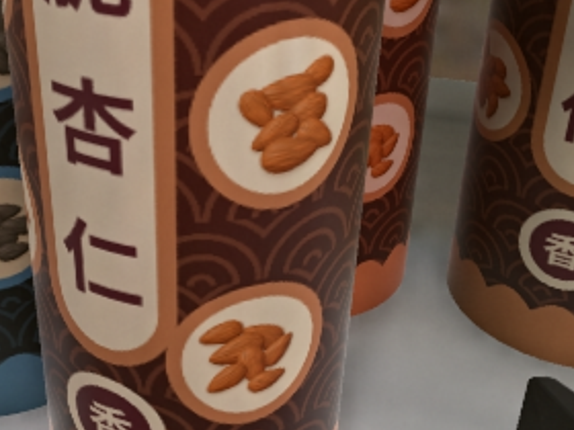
Along the viewing direction, how far away is the surface at (107, 357) (inches)? Leave out the unit.
5.9
Length of the straight line joining the surface at (244, 130) and the surface at (185, 357) (inches)? Leave out the unit.
1.8
Farther one, the surface at (244, 130) or the surface at (185, 357)?
surface at (185, 357)
Straight-line distance, the surface at (288, 273) to the surface at (290, 388) (inches)? Leave out the unit.
1.1
I want to know how far the surface at (288, 273) is from the camera. Answer in inches. Leave out the unit.
5.7
